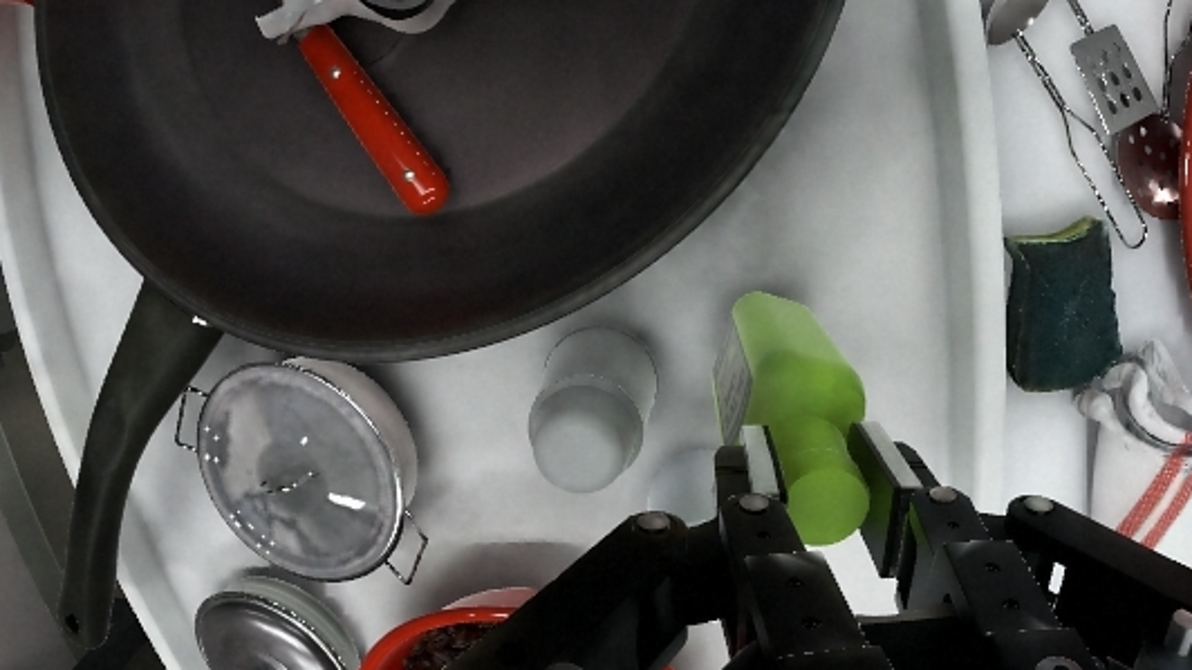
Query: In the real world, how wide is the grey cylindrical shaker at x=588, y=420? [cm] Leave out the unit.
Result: 3.7
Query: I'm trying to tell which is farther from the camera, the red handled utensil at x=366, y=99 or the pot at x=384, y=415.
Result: pot
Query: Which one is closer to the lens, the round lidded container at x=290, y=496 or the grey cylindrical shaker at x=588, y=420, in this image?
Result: grey cylindrical shaker
